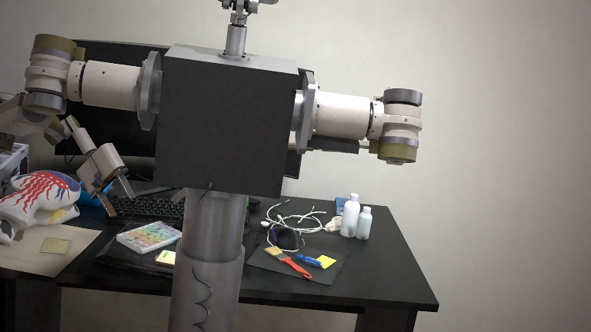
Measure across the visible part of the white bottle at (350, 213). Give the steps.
Physical span ≈ 14.2 cm
Edge pixels: (346, 236), (354, 193)
Apparent span = sqrt((354 - 346)^2 + (236 - 193)^2) = 44 px
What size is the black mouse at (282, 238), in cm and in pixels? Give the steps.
Physical span ≈ 7.4 cm
Edge pixels: (273, 238), (297, 238)
Apparent span = 297 - 273 = 24 px
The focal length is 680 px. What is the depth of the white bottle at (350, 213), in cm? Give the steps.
Distance = focal length * physical span / apparent span = 680 * 14.2 / 44 = 219.5 cm
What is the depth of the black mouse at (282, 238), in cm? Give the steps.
Distance = focal length * physical span / apparent span = 680 * 7.4 / 24 = 209.7 cm
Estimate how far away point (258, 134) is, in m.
1.389
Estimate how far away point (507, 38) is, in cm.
240.5
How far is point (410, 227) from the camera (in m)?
2.622
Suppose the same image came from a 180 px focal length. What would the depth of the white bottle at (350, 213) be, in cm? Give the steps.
Distance = focal length * physical span / apparent span = 180 * 14.2 / 44 = 58.1 cm
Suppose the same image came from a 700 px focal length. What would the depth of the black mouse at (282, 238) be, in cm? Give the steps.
Distance = focal length * physical span / apparent span = 700 * 7.4 / 24 = 215.8 cm
